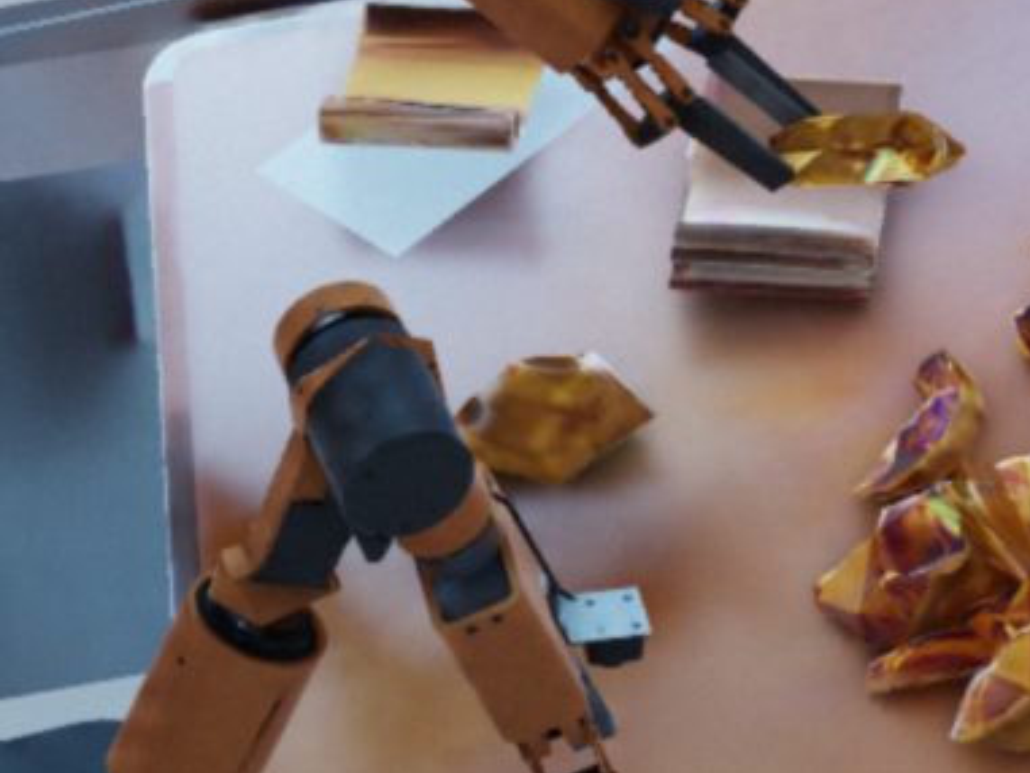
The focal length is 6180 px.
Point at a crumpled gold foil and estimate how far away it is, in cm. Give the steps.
Pixel: (852, 155)
Edges: (869, 114), (869, 183)
Span in pixels = 183 - 114 = 69 px
Actual span ≈ 3.6 cm
Depth = focal length · actual span / span in pixels = 6180 · 3.6 / 69 = 322.4 cm
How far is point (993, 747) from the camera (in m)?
2.95
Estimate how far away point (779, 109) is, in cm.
309.8
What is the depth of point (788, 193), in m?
3.22
